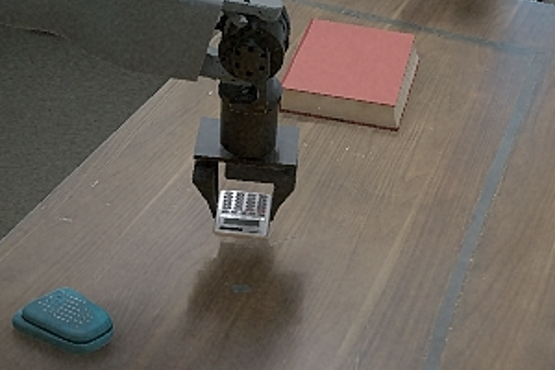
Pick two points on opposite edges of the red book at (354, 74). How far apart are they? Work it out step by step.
Real size: about 17.8 cm
Edges: (288, 63), (412, 84)
Size in the image = sqrt((412 - 288)^2 + (84 - 63)^2) = 126 px
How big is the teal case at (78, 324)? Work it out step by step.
Real size: about 9.0 cm
Edges: (26, 303), (112, 338)
Size in the image = sqrt((112 - 26)^2 + (338 - 303)^2) = 93 px
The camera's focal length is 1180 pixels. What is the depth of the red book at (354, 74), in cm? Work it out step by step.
Distance from the camera = focal length * real size / size in the image = 1180 * 17.8 / 126 = 166.7 cm
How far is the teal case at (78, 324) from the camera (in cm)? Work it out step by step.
Distance from the camera = focal length * real size / size in the image = 1180 * 9.0 / 93 = 114.2 cm
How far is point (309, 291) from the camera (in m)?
1.244
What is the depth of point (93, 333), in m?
1.109
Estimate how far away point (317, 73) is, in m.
1.593
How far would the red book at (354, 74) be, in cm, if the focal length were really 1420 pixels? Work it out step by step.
Distance from the camera = focal length * real size / size in the image = 1420 * 17.8 / 126 = 200.6 cm
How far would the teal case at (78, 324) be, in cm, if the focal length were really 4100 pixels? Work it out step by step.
Distance from the camera = focal length * real size / size in the image = 4100 * 9.0 / 93 = 396.8 cm
